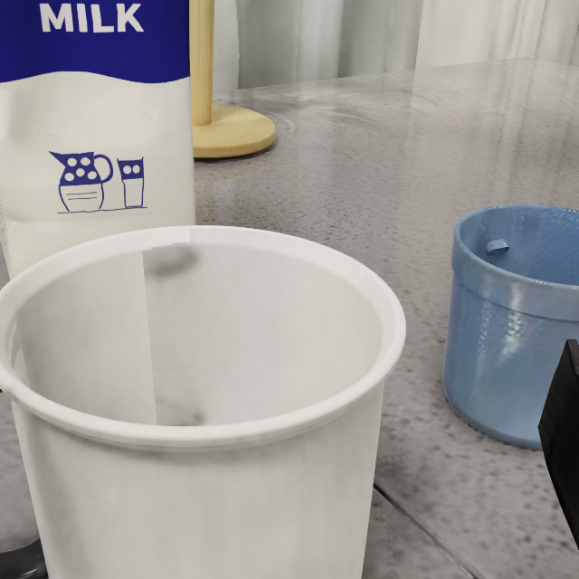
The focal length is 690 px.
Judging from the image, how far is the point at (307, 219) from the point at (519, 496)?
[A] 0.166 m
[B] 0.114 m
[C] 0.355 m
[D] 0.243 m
[D]
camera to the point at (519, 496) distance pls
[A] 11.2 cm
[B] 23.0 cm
[B]
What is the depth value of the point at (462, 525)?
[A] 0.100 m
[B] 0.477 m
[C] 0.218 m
[C]
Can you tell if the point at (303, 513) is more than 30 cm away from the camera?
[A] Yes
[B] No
[B]
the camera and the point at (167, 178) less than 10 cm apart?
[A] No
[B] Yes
[A]
